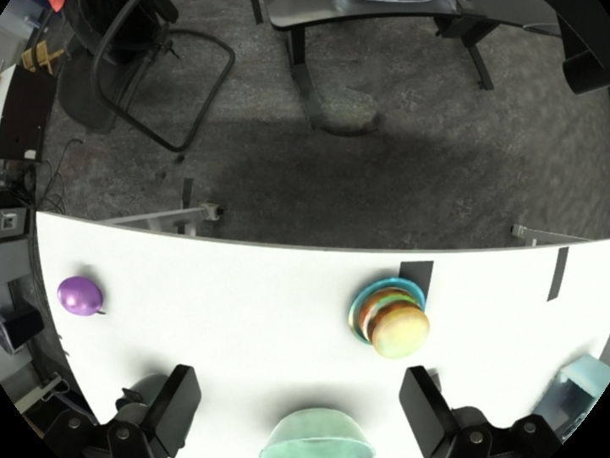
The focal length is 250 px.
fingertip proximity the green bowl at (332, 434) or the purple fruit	the green bowl
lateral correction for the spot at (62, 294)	left
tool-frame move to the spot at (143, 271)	left 8.2 in; down 1.1 in; forward 6.7 in
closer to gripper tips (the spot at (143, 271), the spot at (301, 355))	the spot at (301, 355)
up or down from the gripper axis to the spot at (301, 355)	down
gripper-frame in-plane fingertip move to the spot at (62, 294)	left 13.0 in; down 2.4 in
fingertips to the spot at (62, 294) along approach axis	4.1 in
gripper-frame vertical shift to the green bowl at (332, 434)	down 8.5 in
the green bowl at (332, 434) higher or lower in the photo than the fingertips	lower
